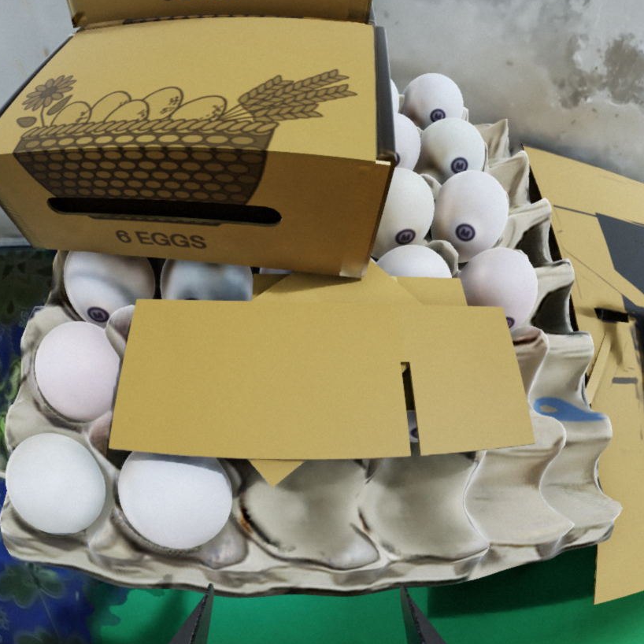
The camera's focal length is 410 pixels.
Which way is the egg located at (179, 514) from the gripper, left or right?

left

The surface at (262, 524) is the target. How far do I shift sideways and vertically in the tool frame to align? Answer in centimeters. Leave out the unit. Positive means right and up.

[-1.8, -2.4]

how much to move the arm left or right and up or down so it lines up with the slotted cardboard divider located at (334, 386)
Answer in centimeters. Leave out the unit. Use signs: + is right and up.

[0.9, 4.0]

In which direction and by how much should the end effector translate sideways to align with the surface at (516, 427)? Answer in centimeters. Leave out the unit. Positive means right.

7.3

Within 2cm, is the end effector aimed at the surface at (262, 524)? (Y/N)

N

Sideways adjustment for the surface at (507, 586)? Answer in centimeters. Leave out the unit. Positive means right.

18.8

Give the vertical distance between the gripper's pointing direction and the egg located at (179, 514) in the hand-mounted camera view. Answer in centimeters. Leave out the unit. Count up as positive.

0.3

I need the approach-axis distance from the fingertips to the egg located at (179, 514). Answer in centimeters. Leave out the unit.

2.8

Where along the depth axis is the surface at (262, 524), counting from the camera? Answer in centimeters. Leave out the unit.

15.1

